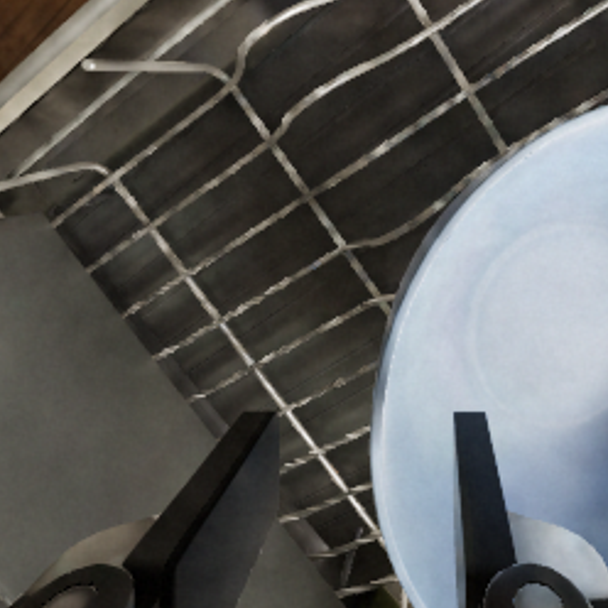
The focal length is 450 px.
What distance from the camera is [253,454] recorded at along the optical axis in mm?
95

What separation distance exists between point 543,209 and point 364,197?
0.12 m

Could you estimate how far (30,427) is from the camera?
0.24 metres

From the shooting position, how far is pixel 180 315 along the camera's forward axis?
13.48 inches

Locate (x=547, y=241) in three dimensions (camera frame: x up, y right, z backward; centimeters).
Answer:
(2.4, 9.7, -16.2)

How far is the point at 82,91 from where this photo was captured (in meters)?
0.18

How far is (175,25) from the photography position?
6.37 inches

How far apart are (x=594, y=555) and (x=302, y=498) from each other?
1.073 ft

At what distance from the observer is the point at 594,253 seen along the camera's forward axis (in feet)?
0.53

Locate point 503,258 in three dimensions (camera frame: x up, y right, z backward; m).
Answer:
(0.018, 0.079, -0.165)

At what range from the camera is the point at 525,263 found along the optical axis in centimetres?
16.5

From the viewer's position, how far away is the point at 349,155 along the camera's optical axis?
0.24 meters

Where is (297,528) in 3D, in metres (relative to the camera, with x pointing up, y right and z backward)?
(-0.144, 0.009, -0.384)

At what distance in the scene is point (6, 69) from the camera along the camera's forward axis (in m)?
1.45

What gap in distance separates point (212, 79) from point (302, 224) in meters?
0.10
